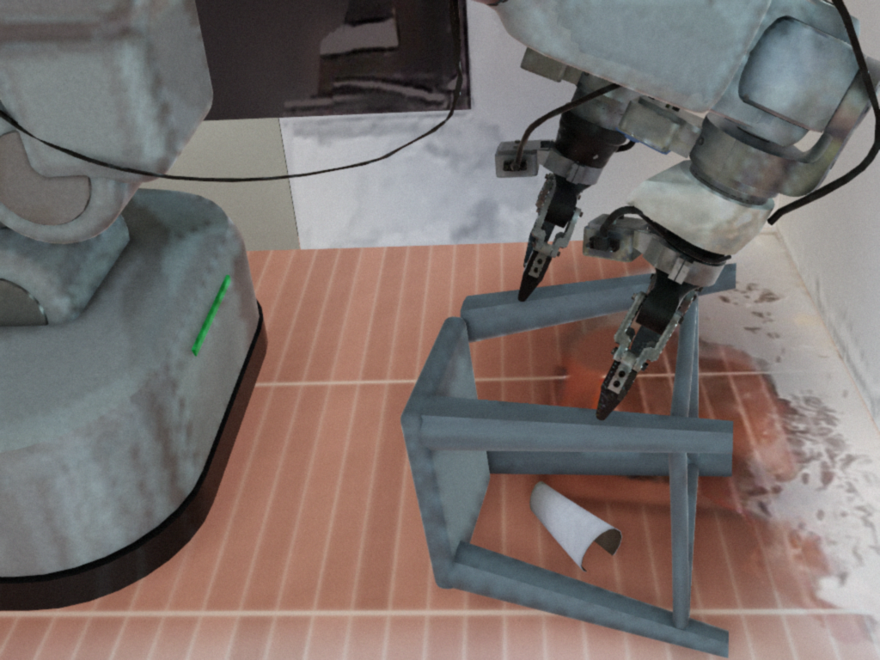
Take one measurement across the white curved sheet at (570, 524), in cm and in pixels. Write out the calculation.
Actual size ~ 4.7 cm
Opposite edges: (559, 544), (582, 507)
Size in pixels = sqrt((582 - 559)**2 + (544 - 507)**2) = 44 px
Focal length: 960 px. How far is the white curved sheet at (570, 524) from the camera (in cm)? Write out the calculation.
Depth = focal length * actual size / size in pixels = 960 * 4.7 / 44 = 102.5 cm
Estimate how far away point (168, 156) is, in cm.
90.5
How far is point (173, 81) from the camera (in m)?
0.905
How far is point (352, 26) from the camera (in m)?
1.450
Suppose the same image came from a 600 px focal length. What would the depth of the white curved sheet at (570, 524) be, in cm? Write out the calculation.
Depth = focal length * actual size / size in pixels = 600 * 4.7 / 44 = 64.1 cm
